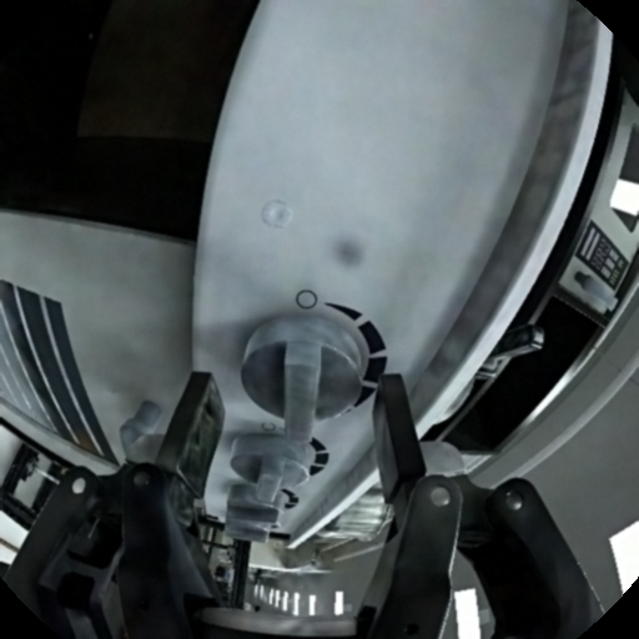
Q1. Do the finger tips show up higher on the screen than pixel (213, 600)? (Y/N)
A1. Y

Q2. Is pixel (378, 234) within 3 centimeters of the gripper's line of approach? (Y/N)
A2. N

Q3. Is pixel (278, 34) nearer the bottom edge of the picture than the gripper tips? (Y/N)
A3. N

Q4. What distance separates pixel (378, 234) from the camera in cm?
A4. 7.8

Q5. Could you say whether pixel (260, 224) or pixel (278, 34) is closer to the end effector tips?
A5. pixel (260, 224)

